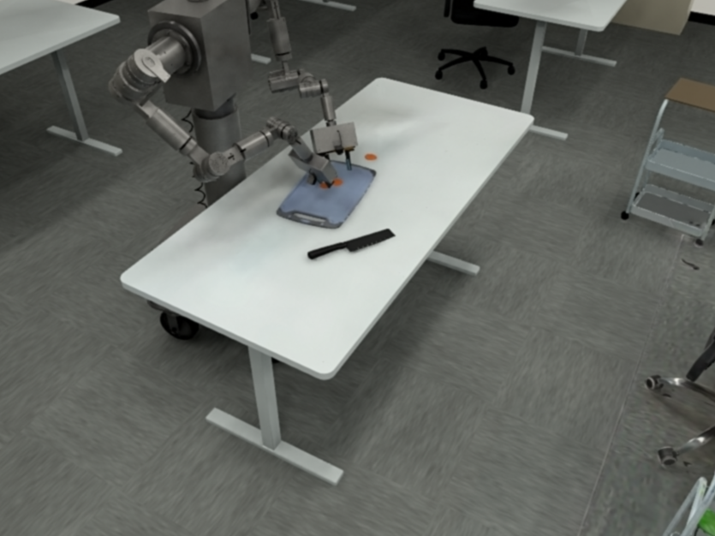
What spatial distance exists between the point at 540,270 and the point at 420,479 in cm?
134.4

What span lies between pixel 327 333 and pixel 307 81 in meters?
0.992

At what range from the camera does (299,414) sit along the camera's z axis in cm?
258.2

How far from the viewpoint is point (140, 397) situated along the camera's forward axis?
8.678 ft

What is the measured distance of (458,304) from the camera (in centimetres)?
306.8

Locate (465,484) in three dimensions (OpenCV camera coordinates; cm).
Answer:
(38.4, 76.9, 234.7)

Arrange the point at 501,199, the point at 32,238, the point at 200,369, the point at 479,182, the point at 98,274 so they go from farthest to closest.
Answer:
the point at 501,199, the point at 32,238, the point at 98,274, the point at 200,369, the point at 479,182

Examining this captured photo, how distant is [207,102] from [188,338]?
1.116 m

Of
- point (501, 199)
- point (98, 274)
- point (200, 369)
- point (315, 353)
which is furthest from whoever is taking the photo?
point (501, 199)

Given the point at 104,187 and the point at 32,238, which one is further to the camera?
the point at 104,187

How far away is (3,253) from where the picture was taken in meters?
3.336

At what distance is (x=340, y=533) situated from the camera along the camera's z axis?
2.203 m

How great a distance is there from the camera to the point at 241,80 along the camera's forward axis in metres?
2.273

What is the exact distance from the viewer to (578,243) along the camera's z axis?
3.423 meters

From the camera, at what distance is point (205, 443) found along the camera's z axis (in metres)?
2.481

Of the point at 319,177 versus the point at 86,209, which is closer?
the point at 319,177

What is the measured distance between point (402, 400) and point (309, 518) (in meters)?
0.614

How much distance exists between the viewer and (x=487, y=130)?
2724 millimetres

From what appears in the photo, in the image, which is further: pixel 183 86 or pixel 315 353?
pixel 183 86

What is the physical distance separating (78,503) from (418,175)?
165.6cm

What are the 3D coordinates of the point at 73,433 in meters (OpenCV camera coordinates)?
(-1.067, 0.624, 2.513)

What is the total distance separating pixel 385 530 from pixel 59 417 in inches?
52.16

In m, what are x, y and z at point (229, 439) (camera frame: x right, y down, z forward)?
(-0.477, 0.644, 2.493)
